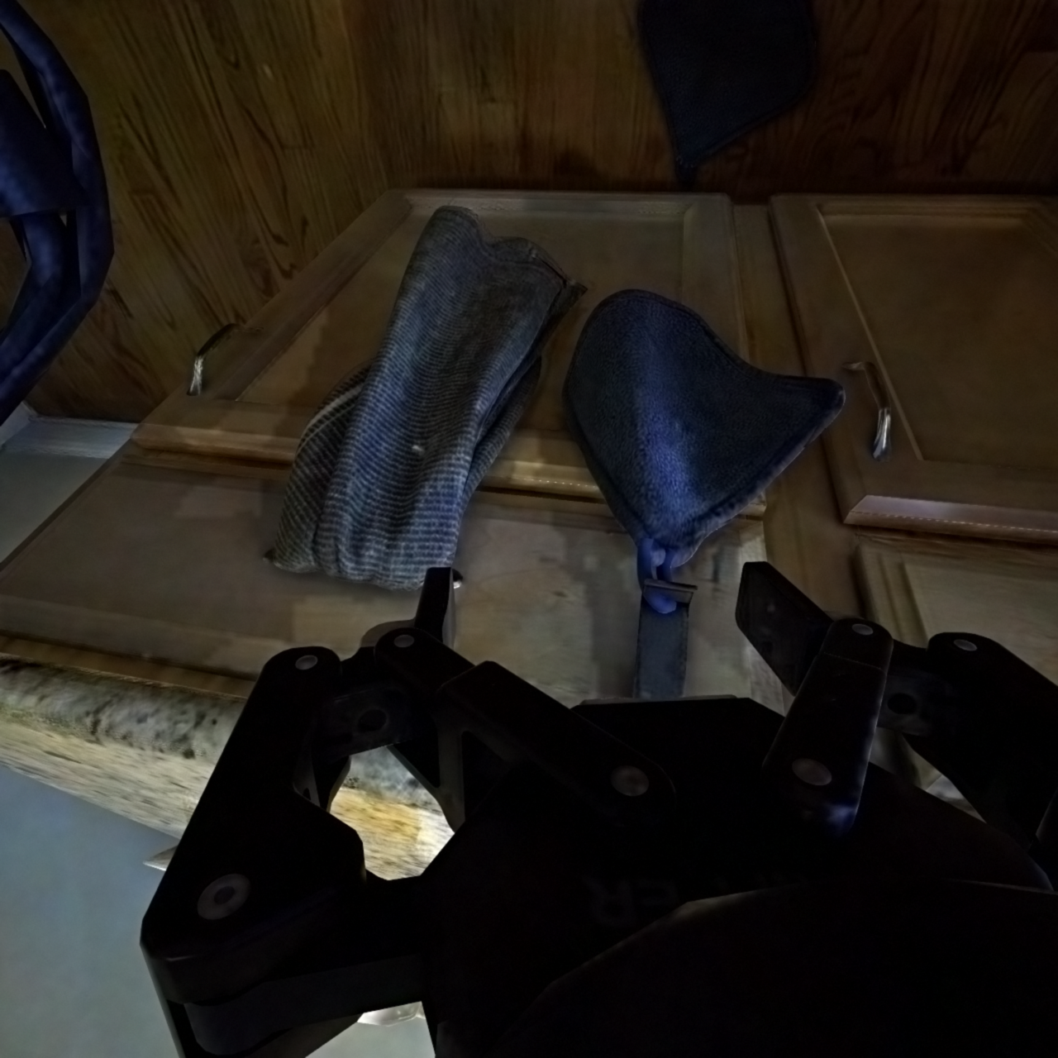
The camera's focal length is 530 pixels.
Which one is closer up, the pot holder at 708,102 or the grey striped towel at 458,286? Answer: The grey striped towel.
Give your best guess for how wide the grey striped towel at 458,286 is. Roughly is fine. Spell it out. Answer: Twelve centimetres.
